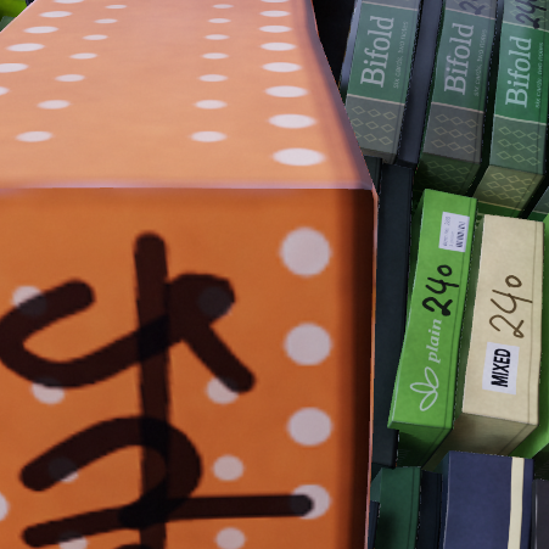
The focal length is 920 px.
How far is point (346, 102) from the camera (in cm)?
42.0
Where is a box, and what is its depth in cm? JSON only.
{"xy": [432, 256], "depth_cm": 39.8}
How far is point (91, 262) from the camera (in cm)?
4.9
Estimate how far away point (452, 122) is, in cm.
42.2
